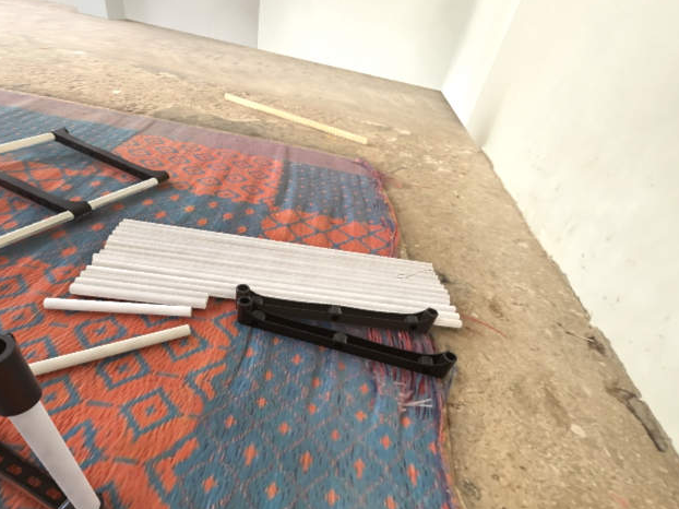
Operator: Tell me which of the black crossbar at (364, 347) and the long white rod at (395, 281) is more distant from the lens.
Robot: the long white rod
Operator: Tell me which of pixel (168, 240) and the short white rod at (85, 306) is more distant from the lens.
Robot: pixel (168, 240)
Operator: Tell me which of pixel (22, 480) and pixel (341, 256) is more distant from the lens.
Robot: pixel (341, 256)
